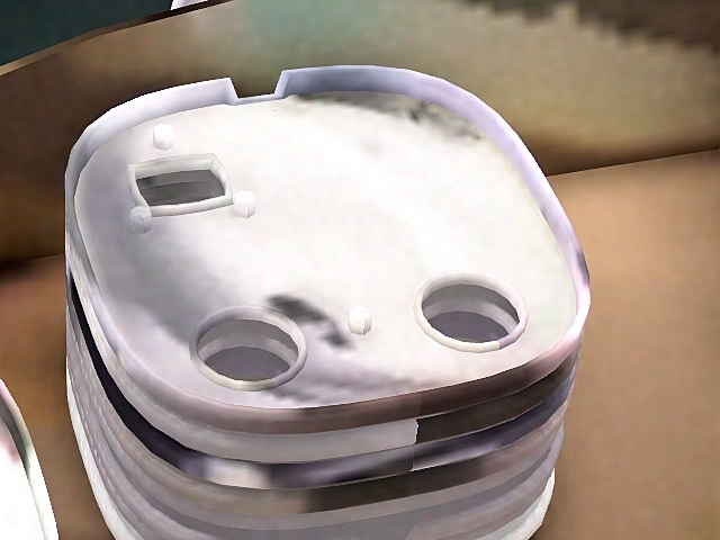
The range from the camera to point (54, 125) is 56 centimeters.
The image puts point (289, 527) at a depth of 49 centimeters.
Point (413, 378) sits 49 centimeters from the camera.
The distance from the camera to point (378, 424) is 49 centimeters.
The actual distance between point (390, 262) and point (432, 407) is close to 5 centimeters.
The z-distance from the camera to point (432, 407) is 48 centimeters.
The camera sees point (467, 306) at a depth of 52 centimeters.
